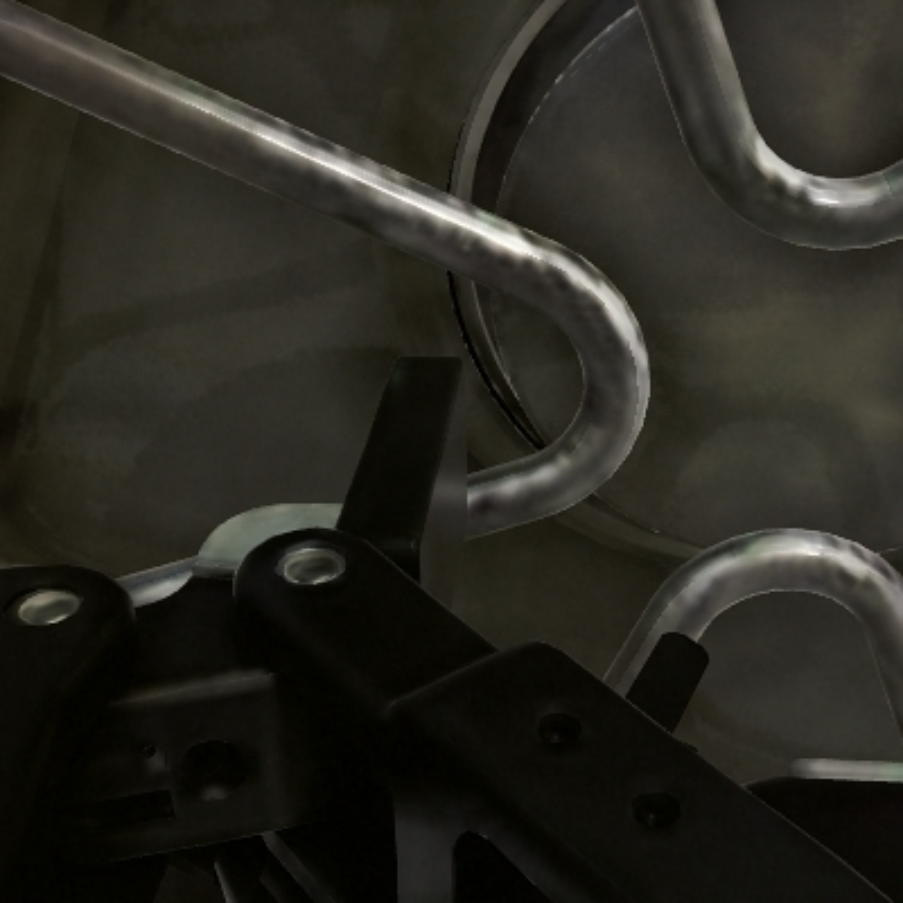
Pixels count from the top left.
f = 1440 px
**Question:** The point at column 400, row 120, the point at column 3, row 518: which is nearer to the fingertips? Tell me briefly.
**Answer:** It's the point at column 400, row 120 that's closer.

